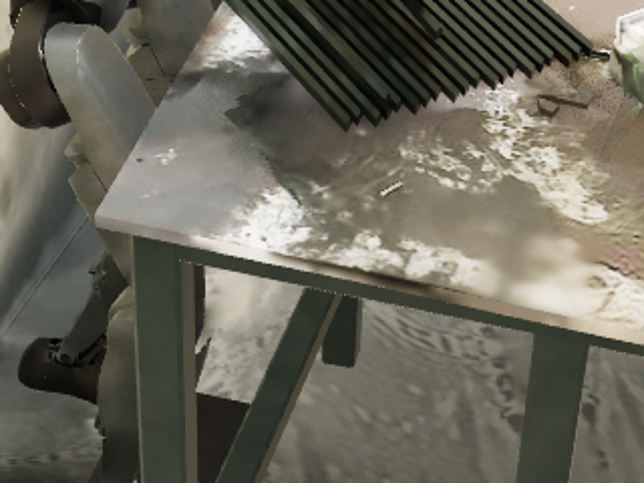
(1) depth from camera for the dark moulding strip located at (x=532, y=13)
Measure in feet. Round it.
Solution: 6
(2) How far into the scene is the point at (x=327, y=61), counting from the camera, in feet? Round it.
Solution: 6
(3) Give me the depth of the point at (x=403, y=93). Measure in feet. Round it.
Solution: 6
